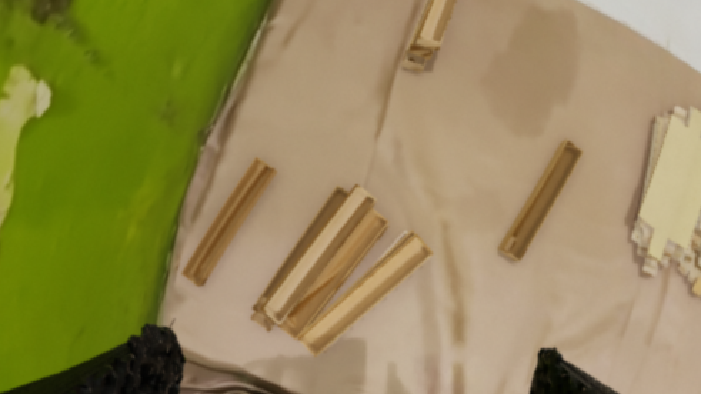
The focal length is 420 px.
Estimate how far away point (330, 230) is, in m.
0.360
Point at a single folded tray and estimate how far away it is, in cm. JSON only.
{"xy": [210, 241], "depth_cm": 39.1}
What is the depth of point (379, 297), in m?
0.363
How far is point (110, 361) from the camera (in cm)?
7.0
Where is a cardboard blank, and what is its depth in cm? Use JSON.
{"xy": [680, 147], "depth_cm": 36.6}
